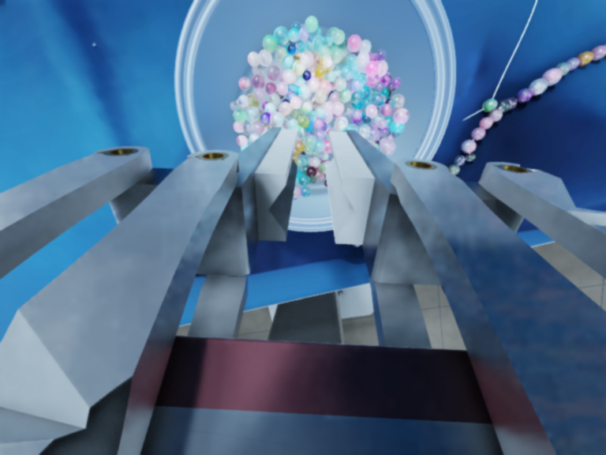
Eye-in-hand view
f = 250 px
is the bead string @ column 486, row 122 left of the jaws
Nope.
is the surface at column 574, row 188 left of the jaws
Nope.
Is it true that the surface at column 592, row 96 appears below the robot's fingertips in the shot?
Nope.
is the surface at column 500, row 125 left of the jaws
Nope.
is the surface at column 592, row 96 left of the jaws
Nope.
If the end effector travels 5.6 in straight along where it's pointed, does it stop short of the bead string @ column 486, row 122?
Nope.
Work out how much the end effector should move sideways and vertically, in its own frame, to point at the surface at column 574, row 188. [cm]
20 cm to the right, then 4 cm down.
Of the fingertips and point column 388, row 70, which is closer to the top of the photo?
Point column 388, row 70.
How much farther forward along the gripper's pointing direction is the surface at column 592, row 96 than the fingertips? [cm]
8 cm.
